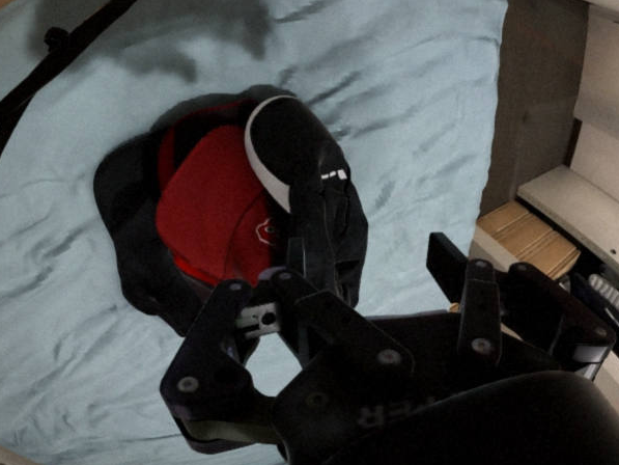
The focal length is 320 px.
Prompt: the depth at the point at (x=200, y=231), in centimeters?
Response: 28.1 cm or so.

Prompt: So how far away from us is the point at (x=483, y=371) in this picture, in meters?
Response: Around 0.067 m.

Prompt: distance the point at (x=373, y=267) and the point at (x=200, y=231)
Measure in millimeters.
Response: The distance is about 421 mm.

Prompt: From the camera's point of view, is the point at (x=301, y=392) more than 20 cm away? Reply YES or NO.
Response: NO.

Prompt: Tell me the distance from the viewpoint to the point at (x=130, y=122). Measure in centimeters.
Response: Around 28.6 cm.

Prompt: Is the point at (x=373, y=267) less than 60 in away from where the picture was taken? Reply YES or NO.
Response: YES.

